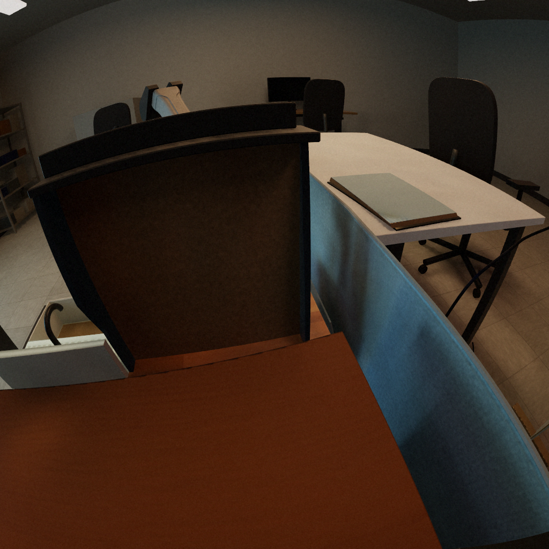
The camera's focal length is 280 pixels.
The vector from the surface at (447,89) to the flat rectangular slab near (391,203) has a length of 0.997 metres.
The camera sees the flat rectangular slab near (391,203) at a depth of 0.572 metres.
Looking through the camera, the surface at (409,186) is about 0.671 metres away.
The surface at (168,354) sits 0.486 metres from the camera.
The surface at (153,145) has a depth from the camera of 0.280 metres.
